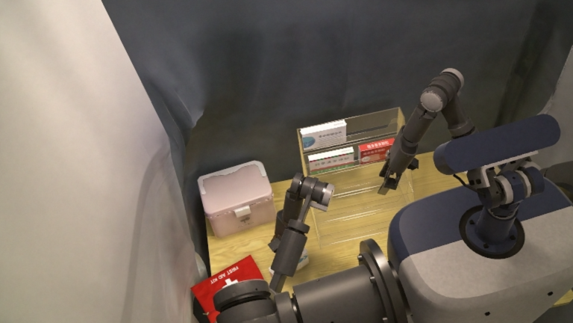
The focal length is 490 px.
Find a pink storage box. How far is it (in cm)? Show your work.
Location: (241, 203)
Edges: (203, 209), (271, 187)
Span in pixels = √((271 − 203)² + (209 − 187)²) = 71 px
Real span ≈ 21.9 cm
Depth = focal length × real span / span in pixels = 490 × 21.9 / 71 = 151.1 cm
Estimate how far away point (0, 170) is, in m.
0.589
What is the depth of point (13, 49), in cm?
66.3
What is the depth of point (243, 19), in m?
1.194
